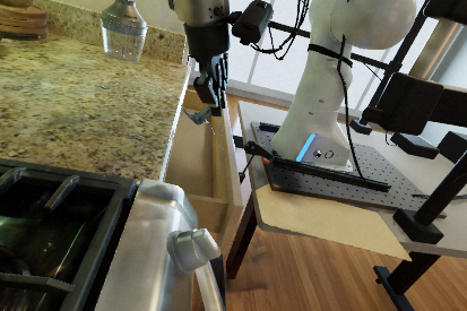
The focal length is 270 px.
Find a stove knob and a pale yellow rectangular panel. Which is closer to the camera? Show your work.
Stove knob: at (193, 247), depth ≈ 27.6 cm
Pale yellow rectangular panel: at (273, 214), depth ≈ 48.8 cm
Comparison: 27.6 < 48.8
Closer: stove knob
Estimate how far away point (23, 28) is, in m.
0.744
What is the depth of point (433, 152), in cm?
97.2
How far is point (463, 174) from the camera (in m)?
0.472
